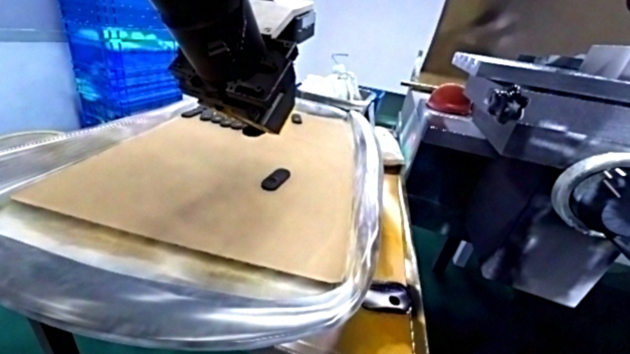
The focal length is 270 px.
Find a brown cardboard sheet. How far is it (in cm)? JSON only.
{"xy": [168, 185], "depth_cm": 27.9}
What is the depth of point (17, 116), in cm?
122.1
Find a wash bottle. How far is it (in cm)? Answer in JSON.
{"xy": [340, 80], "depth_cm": 63.2}
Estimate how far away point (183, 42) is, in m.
0.167
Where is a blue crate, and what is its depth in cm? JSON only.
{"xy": [124, 58], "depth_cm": 128.4}
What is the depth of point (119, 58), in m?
1.261
